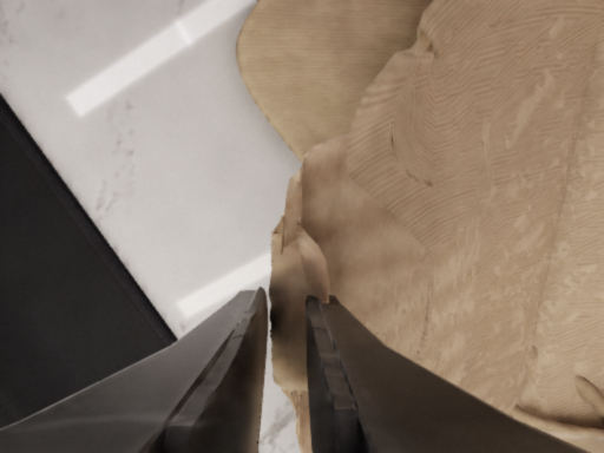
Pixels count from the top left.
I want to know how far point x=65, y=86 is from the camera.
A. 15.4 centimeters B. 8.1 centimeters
A.
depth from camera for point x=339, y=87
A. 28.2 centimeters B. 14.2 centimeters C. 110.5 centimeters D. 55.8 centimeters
B.
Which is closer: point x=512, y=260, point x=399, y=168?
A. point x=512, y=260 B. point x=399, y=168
B.
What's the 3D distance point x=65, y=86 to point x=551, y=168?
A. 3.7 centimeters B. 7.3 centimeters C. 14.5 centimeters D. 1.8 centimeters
C.
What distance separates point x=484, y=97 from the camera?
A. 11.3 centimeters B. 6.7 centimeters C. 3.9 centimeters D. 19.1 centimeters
A.
